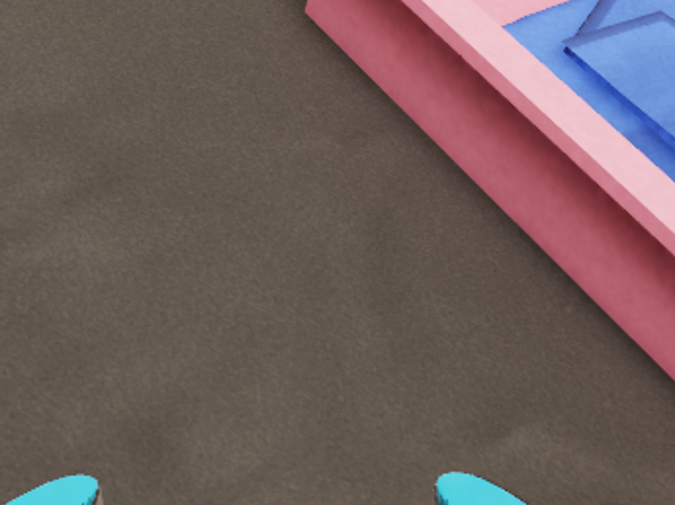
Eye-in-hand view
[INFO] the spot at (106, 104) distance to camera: 50.2 cm
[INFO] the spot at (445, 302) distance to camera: 47.7 cm
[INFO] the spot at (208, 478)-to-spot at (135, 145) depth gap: 9.4 cm
